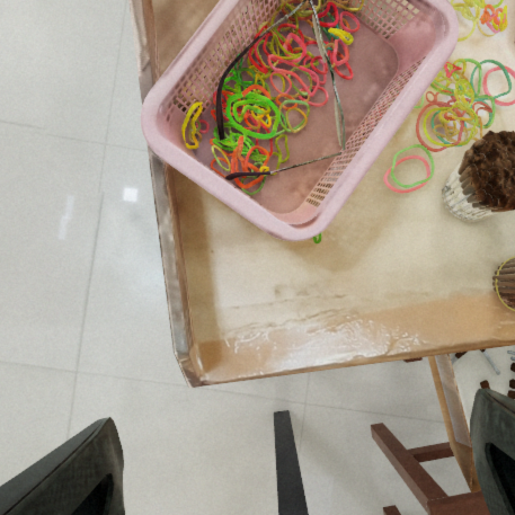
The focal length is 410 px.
Vertically, in the gripper's view, how far is the coloured rubber bands located at <459, 95> from the jaws' center line? I need it in centimeters. A rough figure will do. Digits only. Count up as positive.
+7
What is the lateral distance, with direction, from the gripper tips to the coloured rubber bands located at <459, 95>? I need it in centimeters. A rough figure will do. Digits only. Use signs: + is right.
+17
how far to the pink basket located at <280, 201> from the fingertips
I need it in centimeters. A rough figure will do. Digits only.
29
